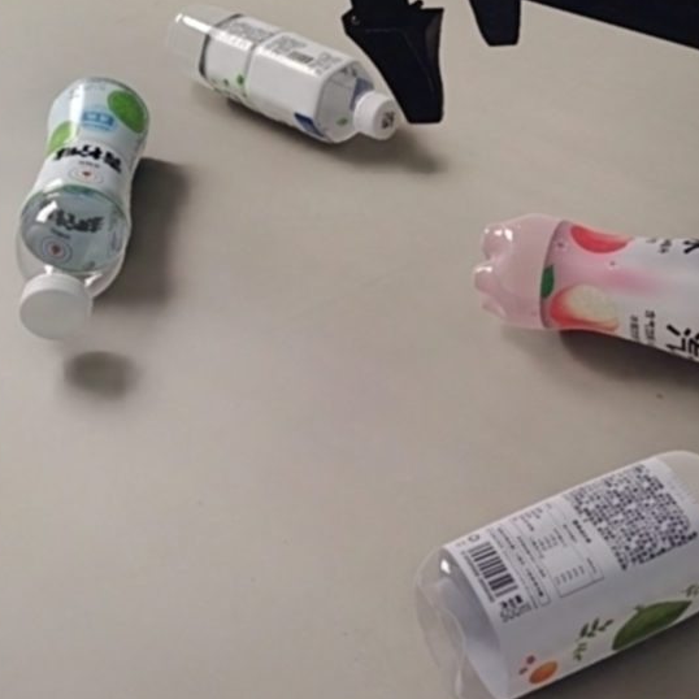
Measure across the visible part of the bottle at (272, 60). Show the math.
Real size ≈ 6.4 cm
Edges: (251, 108), (286, 30)
Size in the image = √((286 − 251)² + (108 − 30)²) = 85 px
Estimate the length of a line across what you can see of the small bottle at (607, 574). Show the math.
Real size ≈ 7.0 cm
Edges: (569, 489), (638, 641)
Size in the image = √((638 − 569)² + (641 − 489)²) = 167 px
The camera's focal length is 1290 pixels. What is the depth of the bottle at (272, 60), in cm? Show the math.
Depth = focal length × real size / size in the image = 1290 × 6.4 / 85 = 97.1 cm
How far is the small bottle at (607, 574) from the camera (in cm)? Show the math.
Depth = focal length × real size / size in the image = 1290 × 7.0 / 167 = 54.1 cm
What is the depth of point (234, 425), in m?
0.707
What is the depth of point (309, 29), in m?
1.072
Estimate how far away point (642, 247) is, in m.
0.697
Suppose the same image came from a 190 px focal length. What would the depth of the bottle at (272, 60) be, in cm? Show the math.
Depth = focal length × real size / size in the image = 190 × 6.4 / 85 = 14.3 cm
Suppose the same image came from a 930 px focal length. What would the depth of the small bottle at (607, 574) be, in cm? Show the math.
Depth = focal length × real size / size in the image = 930 × 7.0 / 167 = 39.0 cm
